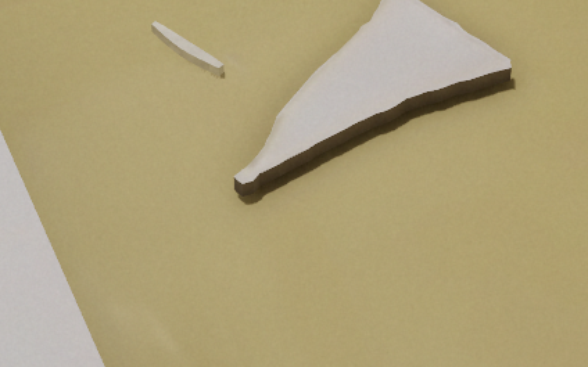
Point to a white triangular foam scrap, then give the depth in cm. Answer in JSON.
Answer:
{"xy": [355, 92], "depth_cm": 70.8}

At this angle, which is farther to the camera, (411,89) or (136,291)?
(411,89)

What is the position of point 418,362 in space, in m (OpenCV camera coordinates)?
(0.029, 0.042, 0.647)

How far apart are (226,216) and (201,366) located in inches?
1.99

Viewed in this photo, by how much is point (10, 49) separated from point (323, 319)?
128 mm

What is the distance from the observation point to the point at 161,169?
694 mm

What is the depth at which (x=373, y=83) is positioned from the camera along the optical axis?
710 millimetres

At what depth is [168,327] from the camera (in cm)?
65.5

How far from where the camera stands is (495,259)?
0.671m

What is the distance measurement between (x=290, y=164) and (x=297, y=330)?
55 mm

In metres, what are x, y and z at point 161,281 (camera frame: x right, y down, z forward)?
(-0.032, 0.024, 0.666)

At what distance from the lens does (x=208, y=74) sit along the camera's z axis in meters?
0.720

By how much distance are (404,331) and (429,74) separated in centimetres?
8.8

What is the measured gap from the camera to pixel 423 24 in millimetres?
727

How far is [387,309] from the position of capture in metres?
0.659

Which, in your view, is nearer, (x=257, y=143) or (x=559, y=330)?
(x=559, y=330)

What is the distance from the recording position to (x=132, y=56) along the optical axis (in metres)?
0.725
